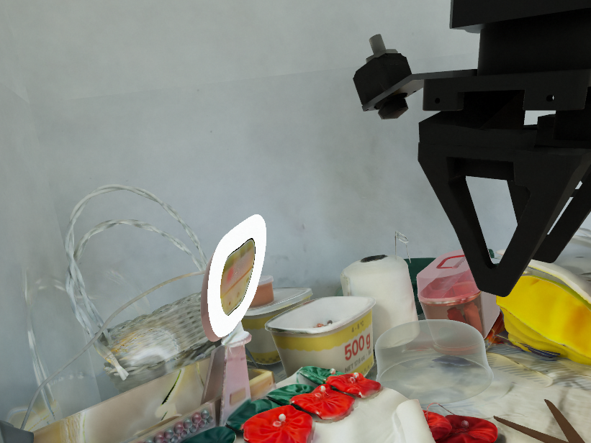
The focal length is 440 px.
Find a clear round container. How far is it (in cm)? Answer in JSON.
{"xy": [411, 346], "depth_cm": 49.6}
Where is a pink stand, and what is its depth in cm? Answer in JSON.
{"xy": [227, 370], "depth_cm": 39.1}
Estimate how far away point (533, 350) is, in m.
0.554
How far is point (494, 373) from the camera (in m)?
0.523
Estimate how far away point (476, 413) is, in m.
0.445
